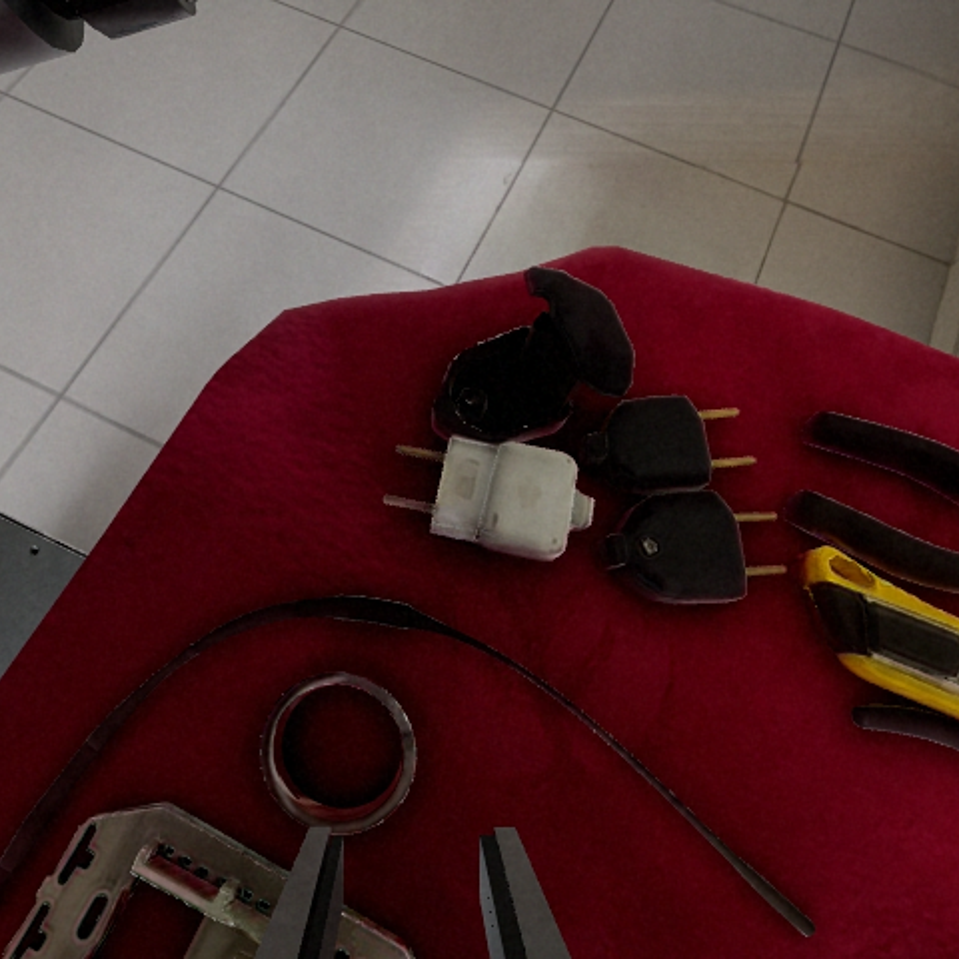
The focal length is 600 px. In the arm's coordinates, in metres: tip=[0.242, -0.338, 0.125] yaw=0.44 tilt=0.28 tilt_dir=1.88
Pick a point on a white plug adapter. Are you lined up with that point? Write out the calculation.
White plug adapter: pixel (476, 498)
Spot straight below the gripper: (403, 795)
Gap right in the image ~ 0.024 m
Gap up in the image ~ 0.091 m
Image right, in the arm's axes = (cos(yaw), sin(yaw)) = (cos(0.44), sin(0.44)) = (0.905, 0.426)
Image up, in the arm's axes = (-sin(yaw), cos(yaw)) = (-0.426, 0.905)
Move = gap right * image right + gap up * image up = 0.024 * (0.905, 0.426) + 0.091 * (-0.426, 0.905) = (-0.017, 0.093) m
Goal = tip + move = (0.242, -0.338) + (-0.017, 0.093) = (0.225, -0.245) m
Length of the move = sqrt((-0.017)**2 + 0.093**2) = 0.095 m
Lined up (within 0.02 m)? 0.095 >= 0.02, so no
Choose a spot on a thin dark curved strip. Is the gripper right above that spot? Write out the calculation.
Thin dark curved strip: pixel (340, 610)
Spot straight below the gripper: (403, 795)
Gap right in the image ~ -0.021 m
Gap up in the image ~ 0.055 m
Image right, in the arm's axes = (cos(yaw), sin(yaw)) = (cos(0.44), sin(0.44)) = (0.905, 0.426)
Image up, in the arm's axes = (-sin(yaw), cos(yaw)) = (-0.426, 0.905)
Move = gap right * image right + gap up * image up = -0.021 * (0.905, 0.426) + 0.055 * (-0.426, 0.905) = (-0.042, 0.041) m
Goal = tip + move = (0.242, -0.338) + (-0.042, 0.041) = (0.200, -0.297) m
Length of the move = sqrt((-0.042)**2 + 0.041**2) = 0.059 m
Lined up (within 0.02 m)? 0.059 >= 0.02, so no
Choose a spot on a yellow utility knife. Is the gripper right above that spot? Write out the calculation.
Yellow utility knife: pixel (924, 674)
Spot straight below the gripper: (403, 795)
Gap right in the image ~ 0.157 m
Gap up in the image ~ 0.035 m
Image right, in the arm's axes = (cos(yaw), sin(yaw)) = (cos(0.44), sin(0.44)) = (0.905, 0.426)
Image up, in the arm's axes = (-sin(yaw), cos(yaw)) = (-0.426, 0.905)
Move = gap right * image right + gap up * image up = 0.157 * (0.905, 0.426) + 0.035 * (-0.426, 0.905) = (0.127, 0.099) m
Goal = tip + move = (0.242, -0.338) + (0.127, 0.099) = (0.369, -0.239) m
Length of the move = sqrt(0.127**2 + 0.099**2) = 0.161 m
Lined up (within 0.02 m)? 0.161 >= 0.02, so no
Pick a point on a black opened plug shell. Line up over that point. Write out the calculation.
Black opened plug shell: pixel (526, 390)
Spot straight below the gripper: (403, 795)
Gap right in the image ~ 0.046 m
Gap up in the image ~ 0.134 m
Image right, in the arm's axes = (cos(yaw), sin(yaw)) = (cos(0.44), sin(0.44)) = (0.905, 0.426)
Image up, in the arm's axes = (-sin(yaw), cos(yaw)) = (-0.426, 0.905)
Move = gap right * image right + gap up * image up = 0.046 * (0.905, 0.426) + 0.134 * (-0.426, 0.905) = (-0.015, 0.141) m
Goal = tip + move = (0.242, -0.338) + (-0.015, 0.141) = (0.227, -0.197) m
Length of the move = sqrt((-0.015)**2 + 0.141**2) = 0.142 m
Lined up before the move (within 0.02 m)? 0.142 >= 0.02, so no
